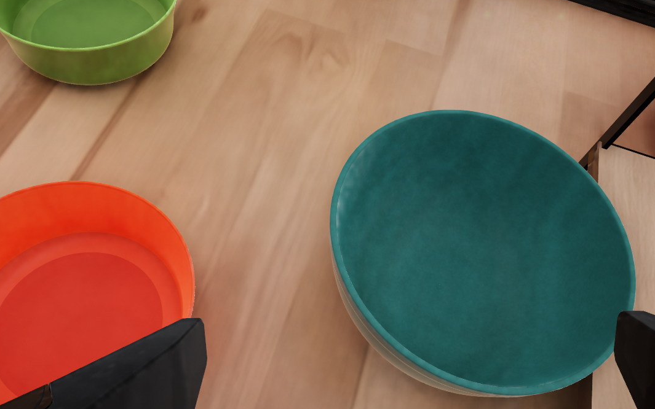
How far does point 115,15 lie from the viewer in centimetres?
38.6

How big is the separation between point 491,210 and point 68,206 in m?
0.234

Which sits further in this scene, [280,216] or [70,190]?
[280,216]

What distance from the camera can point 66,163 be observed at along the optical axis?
0.326 m

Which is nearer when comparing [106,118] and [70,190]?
[70,190]

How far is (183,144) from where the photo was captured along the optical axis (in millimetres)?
345

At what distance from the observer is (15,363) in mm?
265

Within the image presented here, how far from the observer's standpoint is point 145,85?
1.194ft

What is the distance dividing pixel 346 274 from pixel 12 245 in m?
0.173

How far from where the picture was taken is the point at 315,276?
12.33 inches

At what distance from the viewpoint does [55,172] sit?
322 mm

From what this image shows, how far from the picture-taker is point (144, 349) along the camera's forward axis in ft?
0.297

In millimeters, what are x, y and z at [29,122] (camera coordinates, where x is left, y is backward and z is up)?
(182, -337, 50)

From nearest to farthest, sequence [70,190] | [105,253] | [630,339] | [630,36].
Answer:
[630,339], [70,190], [105,253], [630,36]

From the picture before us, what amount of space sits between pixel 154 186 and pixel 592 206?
0.800 ft

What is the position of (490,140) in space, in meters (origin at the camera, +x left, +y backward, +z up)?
(-0.090, -0.305, 0.036)

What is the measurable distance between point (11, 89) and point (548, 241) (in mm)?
338
